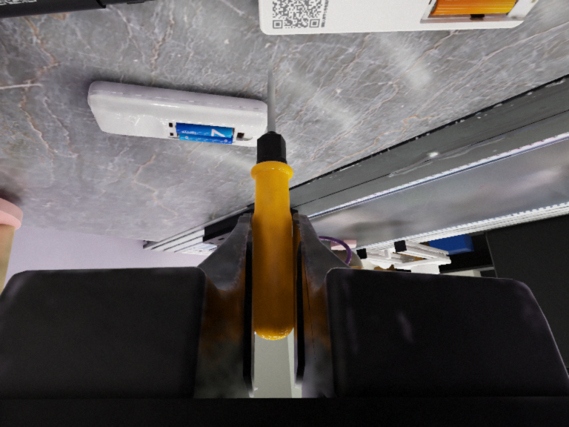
Estimate how far from the lens the spot at (237, 163) is.
36.6 cm
Estimate how far from the lens the spot at (9, 50) is.
19.9 cm
Estimate how far from the lens the spot at (243, 47) is.
21.0 cm
Estimate how far from the lens the spot at (444, 59) is.
23.4 cm
